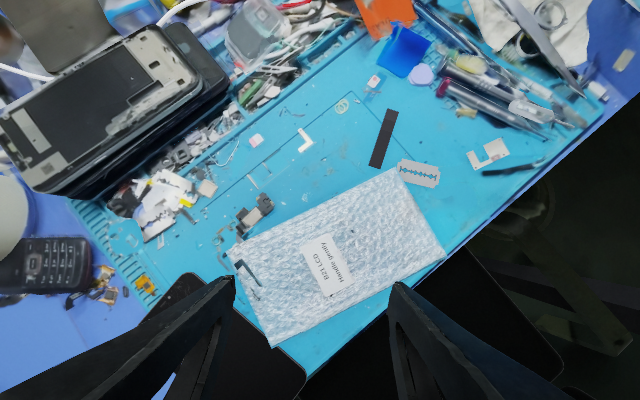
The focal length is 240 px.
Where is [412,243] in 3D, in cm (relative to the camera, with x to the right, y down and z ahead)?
(8.4, 3.9, 22.0)

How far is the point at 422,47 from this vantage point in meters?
0.24

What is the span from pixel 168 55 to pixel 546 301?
0.85 metres

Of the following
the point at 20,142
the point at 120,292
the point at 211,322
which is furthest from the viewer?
the point at 120,292

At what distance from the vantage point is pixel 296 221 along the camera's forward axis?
219 mm

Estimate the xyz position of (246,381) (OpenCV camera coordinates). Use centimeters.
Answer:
(-6.3, 15.5, 20.8)

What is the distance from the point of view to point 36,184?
0.583 ft

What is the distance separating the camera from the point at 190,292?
0.706ft

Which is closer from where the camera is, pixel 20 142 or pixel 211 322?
pixel 211 322

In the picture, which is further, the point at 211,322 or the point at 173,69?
the point at 173,69

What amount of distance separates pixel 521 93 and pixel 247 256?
294 millimetres

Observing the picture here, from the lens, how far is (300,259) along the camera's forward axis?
0.713ft

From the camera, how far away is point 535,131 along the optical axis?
0.23 meters

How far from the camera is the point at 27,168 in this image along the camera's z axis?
17.9 cm

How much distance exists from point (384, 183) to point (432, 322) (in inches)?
6.76

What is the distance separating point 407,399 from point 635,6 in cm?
43.0

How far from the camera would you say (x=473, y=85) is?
0.23 metres
